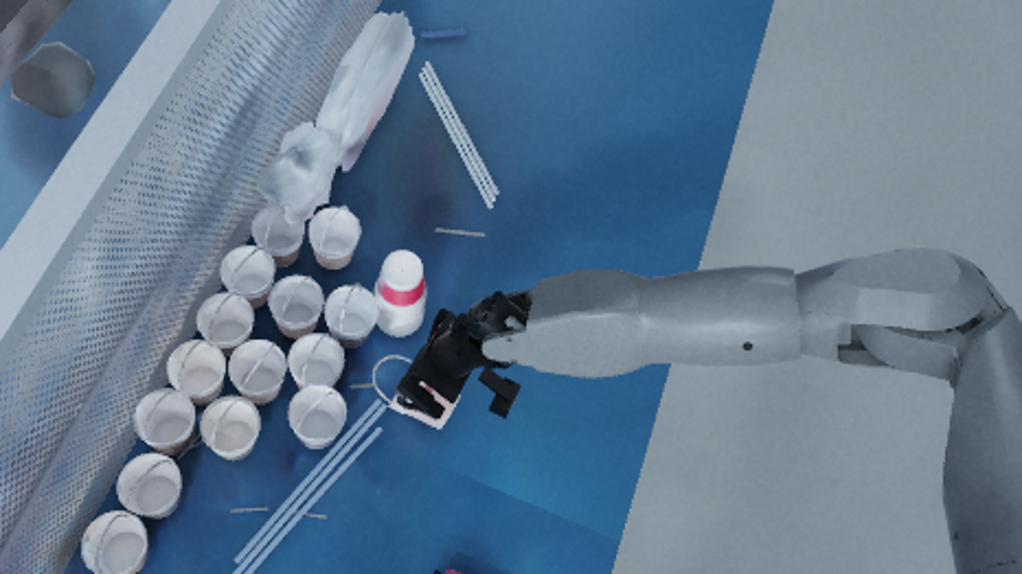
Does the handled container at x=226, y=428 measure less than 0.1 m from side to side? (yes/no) yes
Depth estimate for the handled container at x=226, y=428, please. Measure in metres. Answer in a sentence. The picture puts the handled container at x=226, y=428 at a depth of 1.23 m.
